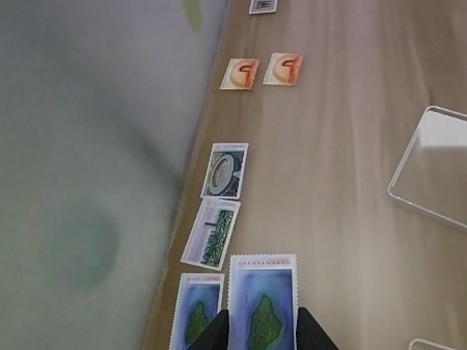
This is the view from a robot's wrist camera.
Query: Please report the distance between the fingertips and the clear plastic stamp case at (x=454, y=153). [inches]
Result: About 6.9 in straight-line.
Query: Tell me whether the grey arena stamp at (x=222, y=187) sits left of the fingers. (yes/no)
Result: Yes
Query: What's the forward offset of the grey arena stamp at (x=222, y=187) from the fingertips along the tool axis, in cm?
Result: Looks like 10.7 cm.
